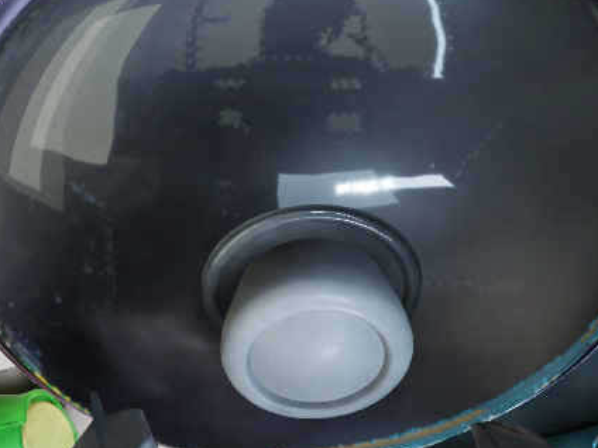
What's the depth to the dark pot lid located at (295, 241) in cm?
Answer: The range from the camera to the dark pot lid located at (295, 241) is 12.7 centimeters.
Need depth of pixel (193, 164) from the camera. Give it in cm.
Answer: The photo places pixel (193, 164) at a depth of 12.1 centimeters.
Distance of pixel (102, 317) from camera < 6 centimeters? (yes/no)
Answer: no
